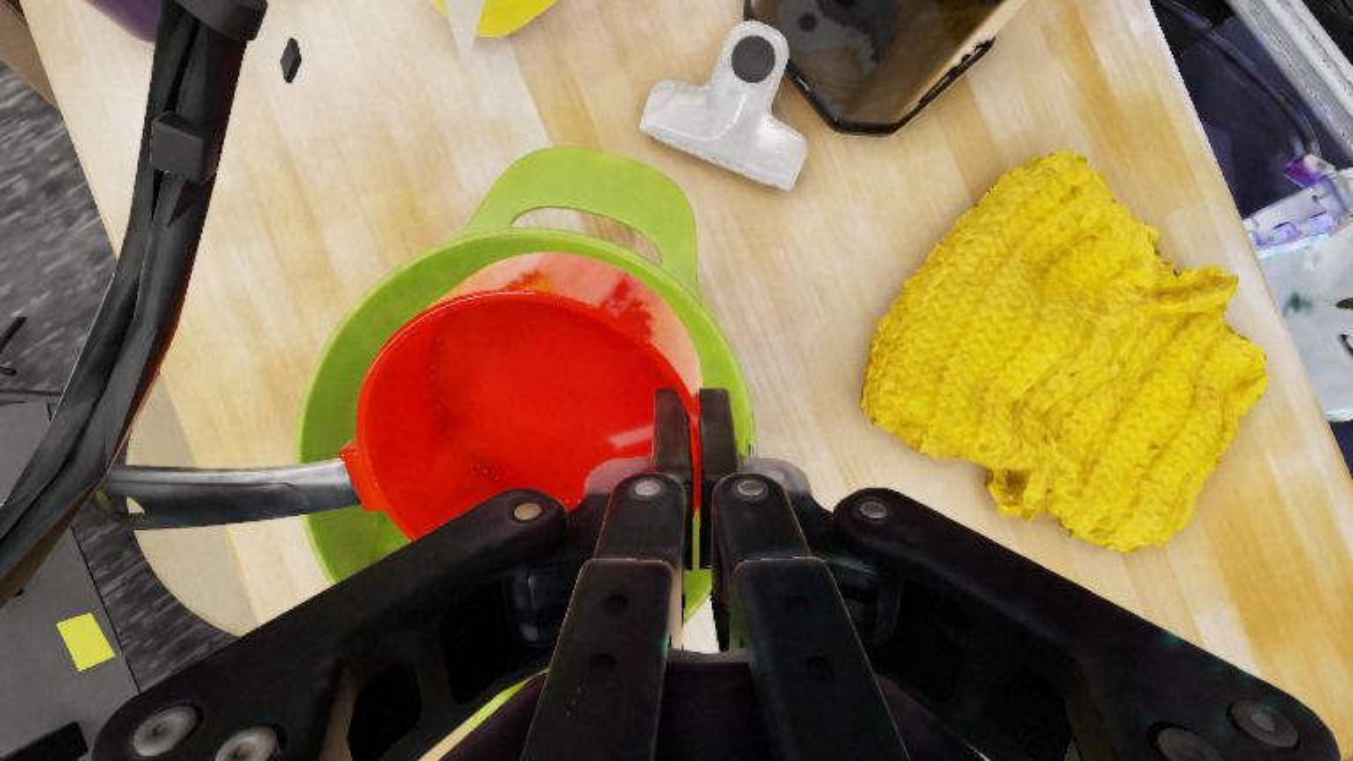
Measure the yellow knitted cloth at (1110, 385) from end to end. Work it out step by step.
True span ≈ 19.5 cm
Edges: (930, 255), (1218, 464)
Apparent span = √((1218 - 930)² + (464 - 255)²) = 356 px
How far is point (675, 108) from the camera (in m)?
0.35
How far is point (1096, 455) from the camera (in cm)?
36.7
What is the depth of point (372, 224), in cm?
36.1
